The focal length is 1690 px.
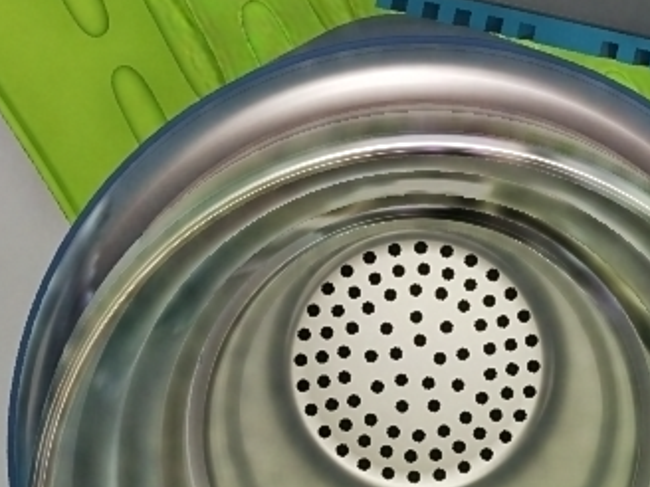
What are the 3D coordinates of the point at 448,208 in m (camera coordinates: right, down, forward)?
(0.010, -0.003, 0.133)

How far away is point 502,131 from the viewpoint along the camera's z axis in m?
0.109

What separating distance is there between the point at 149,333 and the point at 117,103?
0.828 feet

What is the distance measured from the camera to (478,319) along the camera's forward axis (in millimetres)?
160

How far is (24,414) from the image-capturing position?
0.129 metres

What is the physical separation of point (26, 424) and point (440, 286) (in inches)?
1.81

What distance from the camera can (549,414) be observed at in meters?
0.160

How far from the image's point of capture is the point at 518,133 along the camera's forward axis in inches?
4.30

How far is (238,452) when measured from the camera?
0.144m

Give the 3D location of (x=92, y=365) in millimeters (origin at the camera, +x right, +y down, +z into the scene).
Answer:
(-15, 8, 113)

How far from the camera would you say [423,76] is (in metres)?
0.124

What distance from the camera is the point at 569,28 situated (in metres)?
0.192

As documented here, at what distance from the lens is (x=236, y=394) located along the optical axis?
143mm

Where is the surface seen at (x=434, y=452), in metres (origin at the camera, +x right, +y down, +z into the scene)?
(0.010, 0.020, 0.162)
